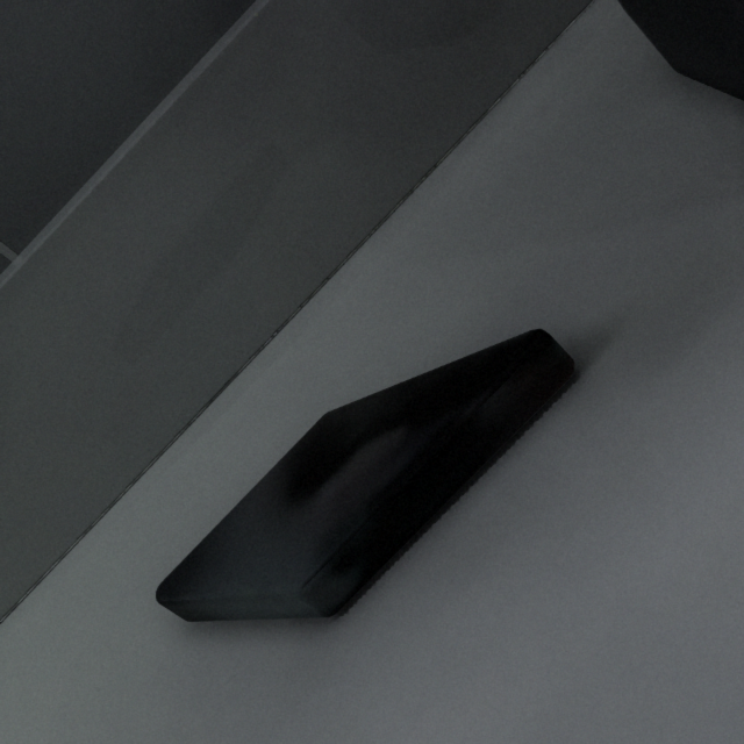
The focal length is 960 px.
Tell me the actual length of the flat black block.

Approximately 124 mm.

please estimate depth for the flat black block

Roughly 283 mm from the viewpoint.

